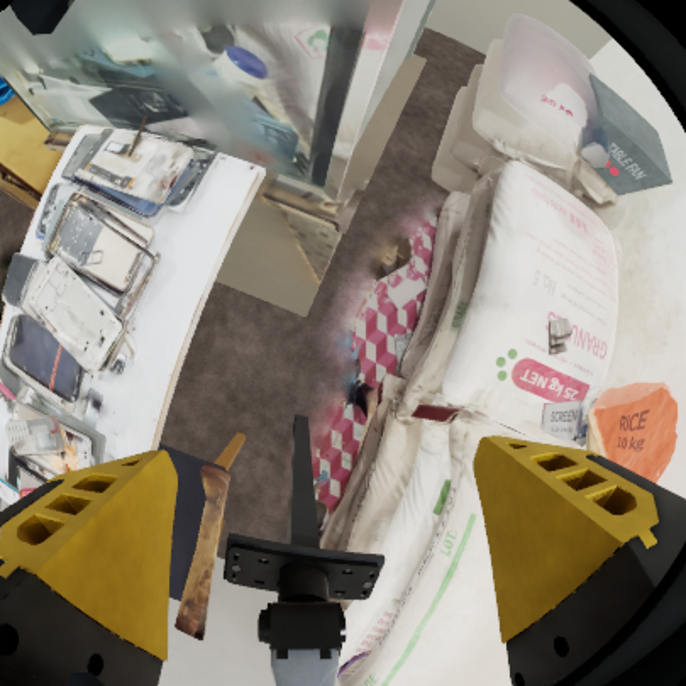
larger camera distance the white phone near (x=160, y=165) or the surface at (x=505, y=532) ... The white phone near (x=160, y=165).
the grey phone near (x=180, y=197) z-depth ... 30.3cm.
range to the surface at (x=114, y=276) ... 29.8cm.
sensor-to-dark blue phone near (x=44, y=365) distance ... 28.1cm.
the surface at (x=188, y=143) observed depth ... 30.5cm.
depth diff the surface at (x=99, y=339) - the surface at (x=534, y=603) ... 24.0cm.
the surface at (x=593, y=575) z distance from camera ... 3.8cm.
